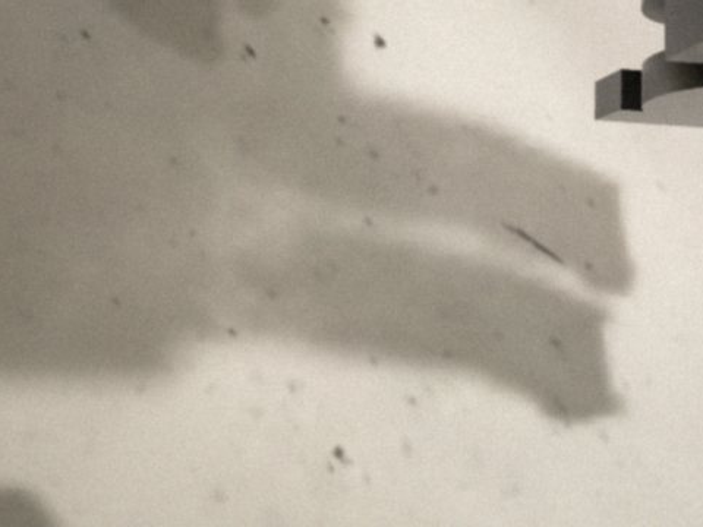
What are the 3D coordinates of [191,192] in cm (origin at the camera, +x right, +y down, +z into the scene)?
(-3.8, -1.7, 18.7)

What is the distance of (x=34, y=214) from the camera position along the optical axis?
17.4 centimetres

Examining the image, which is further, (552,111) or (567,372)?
(552,111)

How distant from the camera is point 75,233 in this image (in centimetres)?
17.6

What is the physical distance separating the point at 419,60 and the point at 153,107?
0.245 feet

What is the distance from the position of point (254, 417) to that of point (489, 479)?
6.0cm

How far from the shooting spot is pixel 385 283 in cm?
19.7

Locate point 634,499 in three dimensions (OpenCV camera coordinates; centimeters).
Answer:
(7.4, 6.2, 20.4)

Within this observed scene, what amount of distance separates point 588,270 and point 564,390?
36 mm

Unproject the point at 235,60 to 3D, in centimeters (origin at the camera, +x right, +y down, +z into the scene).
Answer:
(-2.9, -5.1, 20.0)

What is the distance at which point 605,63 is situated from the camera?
24.2 cm

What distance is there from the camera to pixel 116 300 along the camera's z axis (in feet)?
0.574

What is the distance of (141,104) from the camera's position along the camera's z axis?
0.189 metres

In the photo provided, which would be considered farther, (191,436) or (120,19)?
(120,19)

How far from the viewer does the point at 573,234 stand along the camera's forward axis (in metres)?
0.220

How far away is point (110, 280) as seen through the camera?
6.92 inches

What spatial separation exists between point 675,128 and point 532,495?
0.126m

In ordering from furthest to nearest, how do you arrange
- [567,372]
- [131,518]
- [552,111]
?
1. [552,111]
2. [567,372]
3. [131,518]

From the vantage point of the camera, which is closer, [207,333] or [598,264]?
[207,333]

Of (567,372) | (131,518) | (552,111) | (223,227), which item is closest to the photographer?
(131,518)

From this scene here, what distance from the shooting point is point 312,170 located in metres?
0.199

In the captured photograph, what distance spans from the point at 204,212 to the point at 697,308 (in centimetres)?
14.5

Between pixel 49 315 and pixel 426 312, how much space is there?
88 millimetres
